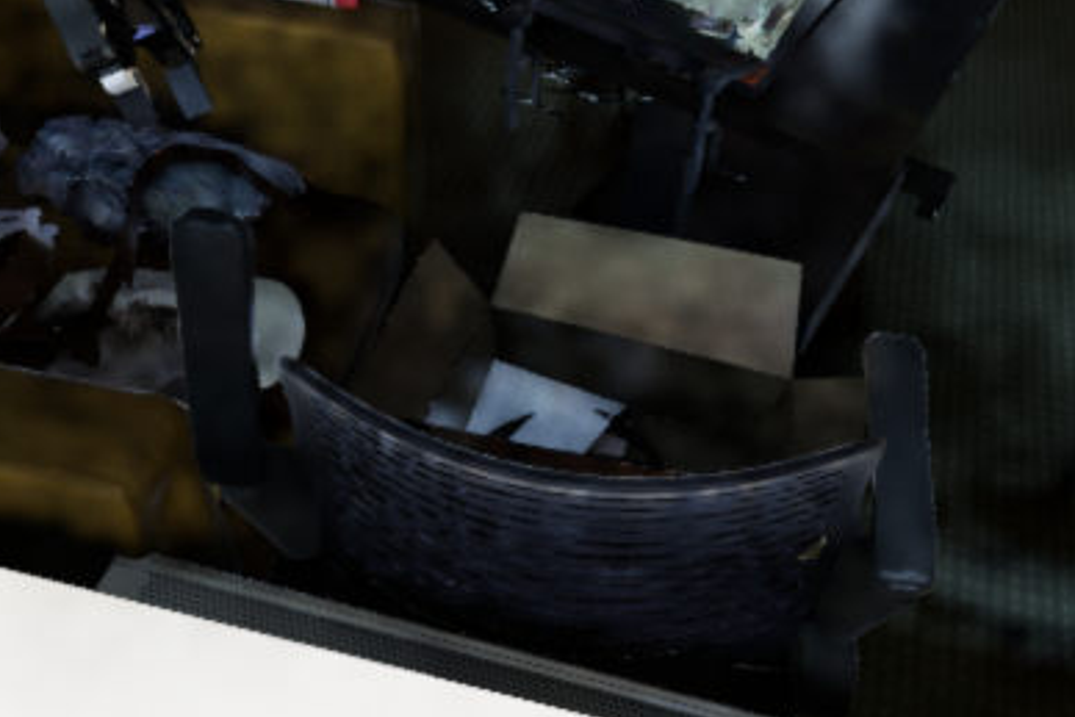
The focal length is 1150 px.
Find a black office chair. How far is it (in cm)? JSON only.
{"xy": [367, 524], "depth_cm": 96.3}
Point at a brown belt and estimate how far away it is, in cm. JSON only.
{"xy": [20, 261], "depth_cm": 121.0}
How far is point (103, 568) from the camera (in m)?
0.95
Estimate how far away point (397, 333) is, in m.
1.06
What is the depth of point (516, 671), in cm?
90.3
